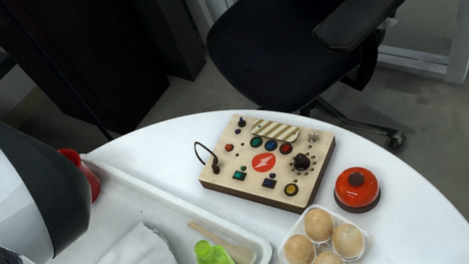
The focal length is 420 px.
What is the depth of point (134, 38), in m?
1.719
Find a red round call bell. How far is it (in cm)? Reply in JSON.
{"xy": [363, 188], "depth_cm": 61.2}
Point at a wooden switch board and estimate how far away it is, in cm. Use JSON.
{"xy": [285, 155], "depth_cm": 68.7}
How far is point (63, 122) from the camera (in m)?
2.013
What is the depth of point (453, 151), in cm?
147.7
